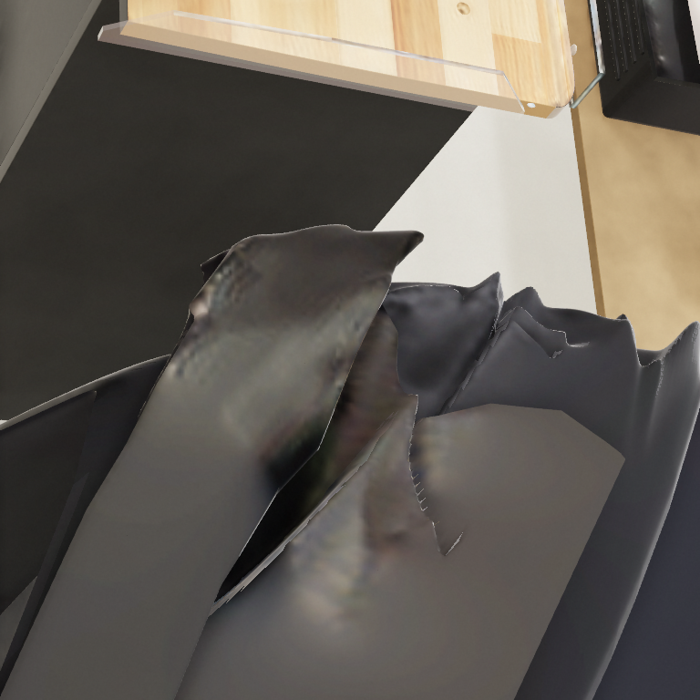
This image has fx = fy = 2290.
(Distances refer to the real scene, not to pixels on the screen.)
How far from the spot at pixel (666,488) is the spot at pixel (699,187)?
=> I get 619 mm.
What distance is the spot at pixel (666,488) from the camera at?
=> Roughly 1171 mm.
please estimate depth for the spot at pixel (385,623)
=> Depth: 1032 mm.
